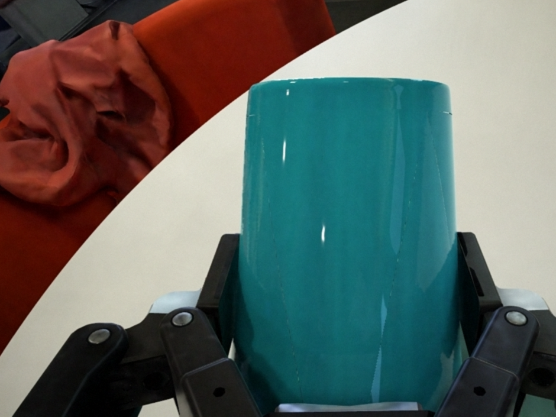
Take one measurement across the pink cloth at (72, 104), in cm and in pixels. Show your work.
Actual size ≈ 33.9 cm
Edges: (72, 38), (72, 204)
Size in the image = 204 − 38 = 166 px
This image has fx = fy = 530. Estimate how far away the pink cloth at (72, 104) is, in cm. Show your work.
Distance = focal length × actual size / size in the image = 530 × 33.9 / 166 = 108.2 cm
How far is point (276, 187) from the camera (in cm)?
13.9
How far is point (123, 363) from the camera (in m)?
0.125
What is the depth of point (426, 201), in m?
0.141
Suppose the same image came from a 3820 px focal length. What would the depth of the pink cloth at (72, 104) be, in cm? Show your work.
Distance = focal length × actual size / size in the image = 3820 × 33.9 / 166 = 780.1 cm
